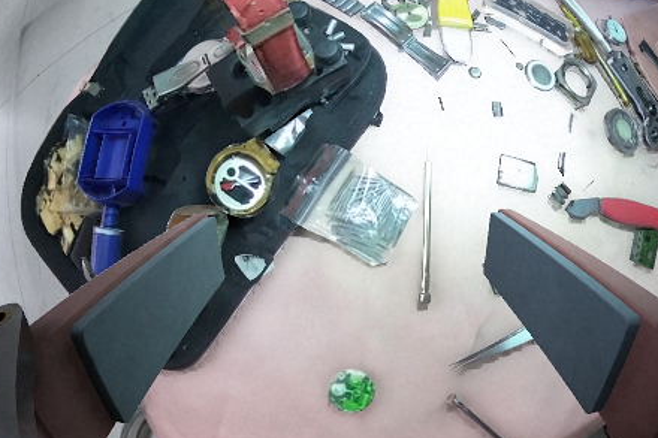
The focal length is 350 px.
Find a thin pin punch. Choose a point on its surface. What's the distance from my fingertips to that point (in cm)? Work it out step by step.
Where the fingertips would meet: at (352, 231), depth ≈ 10.9 cm
Thin pin punch: at (428, 168), depth ≈ 18.2 cm
Forward = object depth - fingertip depth = 18.2 - 10.9 = 7.3 cm
Right of the fingertips ≈ 3.9 cm
Down from the fingertips ≈ -4.0 cm
Straight-line distance = √(forward² + right² + down²) = √(7.3² + 3.9² + (-4.0)²) = 9.2 cm
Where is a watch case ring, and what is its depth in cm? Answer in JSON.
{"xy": [572, 66], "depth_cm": 18.1}
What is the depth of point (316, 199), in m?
0.176
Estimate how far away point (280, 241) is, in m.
0.181
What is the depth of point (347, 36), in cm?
17.2
